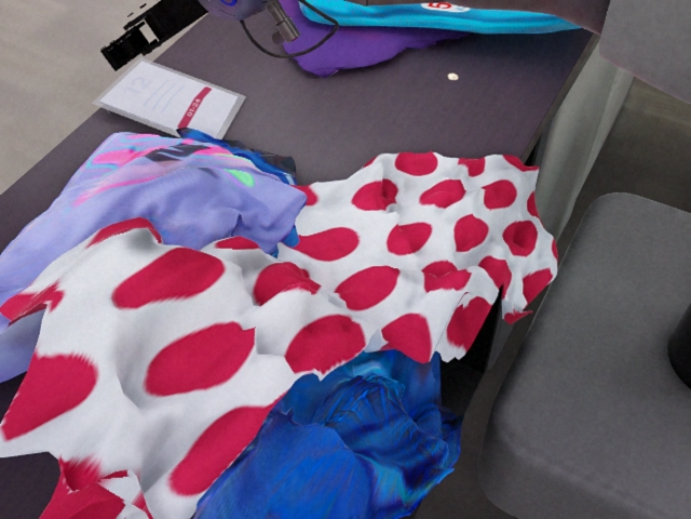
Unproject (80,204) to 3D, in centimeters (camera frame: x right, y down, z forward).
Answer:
(-20.2, -4.2, 53.2)

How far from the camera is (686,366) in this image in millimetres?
848

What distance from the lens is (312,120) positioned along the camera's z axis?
26.70 inches

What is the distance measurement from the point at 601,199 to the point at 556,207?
0.069m

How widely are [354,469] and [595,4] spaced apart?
28.4 cm

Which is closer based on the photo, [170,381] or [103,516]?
[103,516]

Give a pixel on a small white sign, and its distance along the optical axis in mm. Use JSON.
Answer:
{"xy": [161, 92], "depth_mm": 700}

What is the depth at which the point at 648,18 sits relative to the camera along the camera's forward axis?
28.6cm

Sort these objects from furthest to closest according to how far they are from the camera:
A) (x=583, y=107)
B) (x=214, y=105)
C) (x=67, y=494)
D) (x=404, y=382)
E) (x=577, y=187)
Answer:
(x=577, y=187) → (x=583, y=107) → (x=214, y=105) → (x=404, y=382) → (x=67, y=494)

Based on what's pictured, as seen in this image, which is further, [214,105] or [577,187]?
[577,187]

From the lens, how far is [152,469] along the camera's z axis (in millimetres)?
389

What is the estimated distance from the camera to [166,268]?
0.419m

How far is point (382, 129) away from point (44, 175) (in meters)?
0.319

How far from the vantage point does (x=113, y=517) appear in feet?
1.229

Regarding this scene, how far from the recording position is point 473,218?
1.876 feet

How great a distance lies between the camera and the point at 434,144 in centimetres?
65.0

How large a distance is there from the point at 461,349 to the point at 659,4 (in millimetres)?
293

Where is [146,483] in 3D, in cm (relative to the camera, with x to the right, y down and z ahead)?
(-11.1, 12.5, 38.8)
